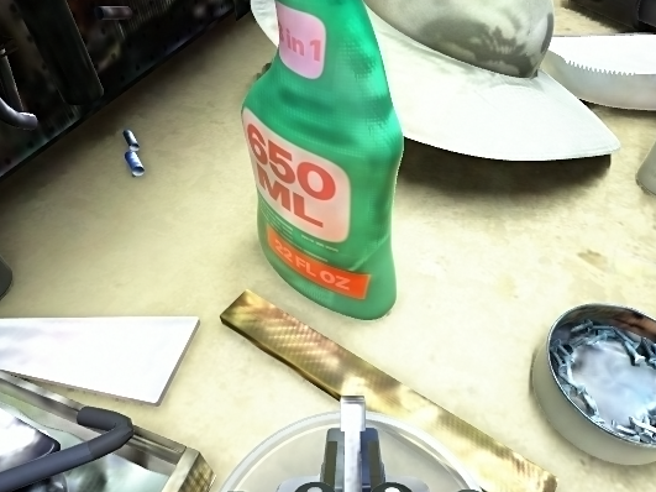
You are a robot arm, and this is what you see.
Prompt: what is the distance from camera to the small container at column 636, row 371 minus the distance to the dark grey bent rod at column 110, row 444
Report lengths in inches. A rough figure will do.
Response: 2 inches

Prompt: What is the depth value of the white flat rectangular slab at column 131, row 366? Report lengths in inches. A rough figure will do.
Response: 11 inches

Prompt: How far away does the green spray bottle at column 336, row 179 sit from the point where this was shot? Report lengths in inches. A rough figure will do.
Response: 9 inches

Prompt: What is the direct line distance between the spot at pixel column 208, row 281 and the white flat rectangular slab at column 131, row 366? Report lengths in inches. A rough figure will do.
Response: 3 inches

